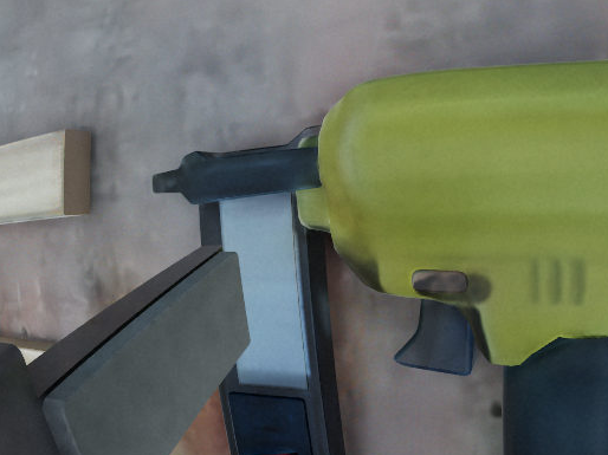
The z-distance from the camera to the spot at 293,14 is 23 centimeters.
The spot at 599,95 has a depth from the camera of 13 centimeters.
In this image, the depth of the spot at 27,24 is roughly 32 centimeters.
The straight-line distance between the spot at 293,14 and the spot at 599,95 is 15 centimeters.
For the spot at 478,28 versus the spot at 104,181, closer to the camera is the spot at 478,28.
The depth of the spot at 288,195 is 20 centimeters.
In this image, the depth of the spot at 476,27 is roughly 20 centimeters.
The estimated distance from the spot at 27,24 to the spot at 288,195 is 25 centimeters.
